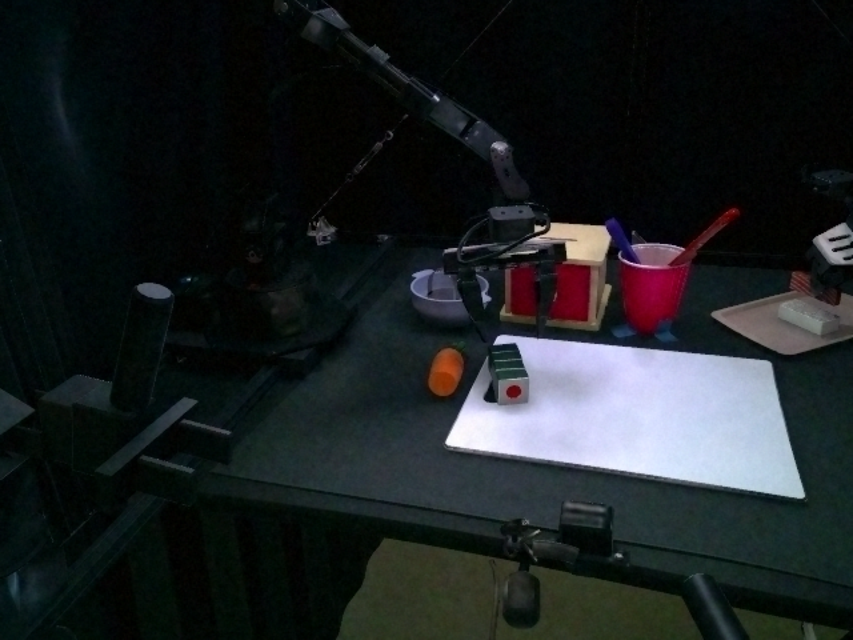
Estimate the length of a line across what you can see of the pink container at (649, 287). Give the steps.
Physical size ≈ 13.2 cm
Opposite edges: (644, 333), (656, 244)
Size in the image = √((656 - 644)² + (333 - 244)²) = 90 px
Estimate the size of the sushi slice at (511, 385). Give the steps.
Physical size ≈ 4.1 cm
Opposite edges: (511, 369), (511, 404)
Size in the image = 404 - 369 = 35 px
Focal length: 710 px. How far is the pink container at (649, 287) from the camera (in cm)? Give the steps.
Distance = focal length · physical size / size in the image = 710 · 13.2 / 90 = 104.1 cm
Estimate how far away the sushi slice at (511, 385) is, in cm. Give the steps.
Distance = focal length · physical size / size in the image = 710 · 4.1 / 35 = 83.2 cm
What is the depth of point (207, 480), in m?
0.765
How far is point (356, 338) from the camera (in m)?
1.046
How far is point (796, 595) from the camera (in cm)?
59.4
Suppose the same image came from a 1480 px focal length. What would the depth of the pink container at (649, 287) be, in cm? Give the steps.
Distance = focal length · physical size / size in the image = 1480 · 13.2 / 90 = 217.1 cm
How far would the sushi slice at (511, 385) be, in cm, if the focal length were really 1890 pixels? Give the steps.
Distance = focal length · physical size / size in the image = 1890 · 4.1 / 35 = 221.4 cm
